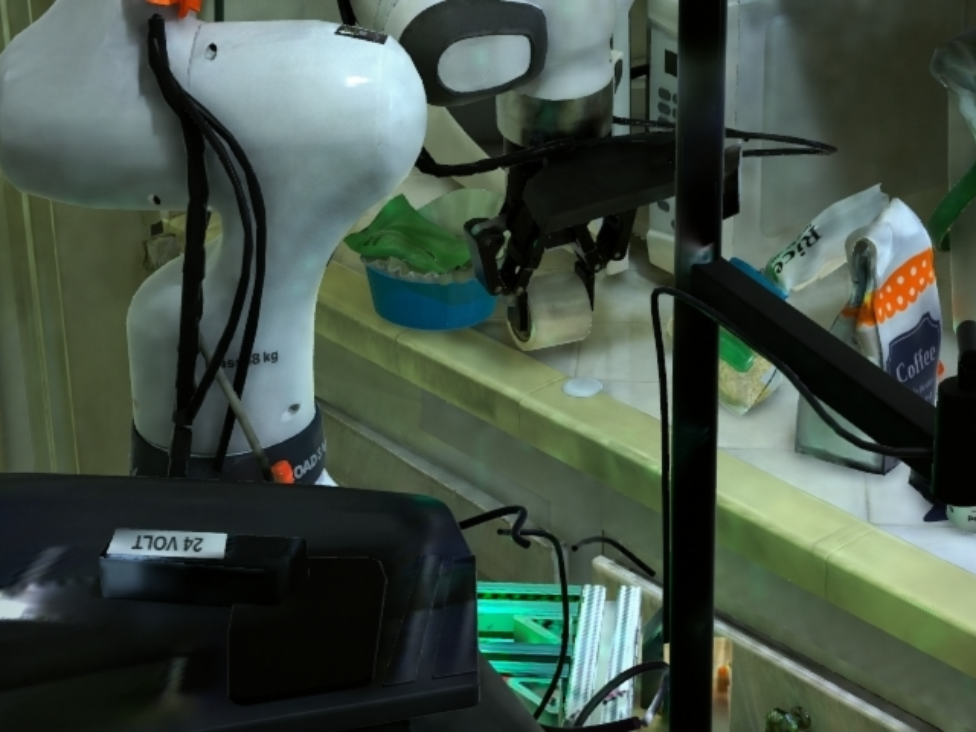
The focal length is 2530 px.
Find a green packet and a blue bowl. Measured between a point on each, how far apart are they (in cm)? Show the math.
Green packet: at (449, 252), depth: about 207.2 cm
Blue bowl: at (423, 302), depth: about 201.8 cm
Difference in the image plane: about 4.7 cm
Depth difference = 207.2 - 201.8 = 5.4 cm
Straight-line distance = sqrt(difference in the image plane^2 + depth difference^2) = sqrt(4.7^2 + 5.4^2) = 7.2 cm
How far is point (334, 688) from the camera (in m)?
1.22
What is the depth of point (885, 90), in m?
2.10
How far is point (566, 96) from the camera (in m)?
1.84
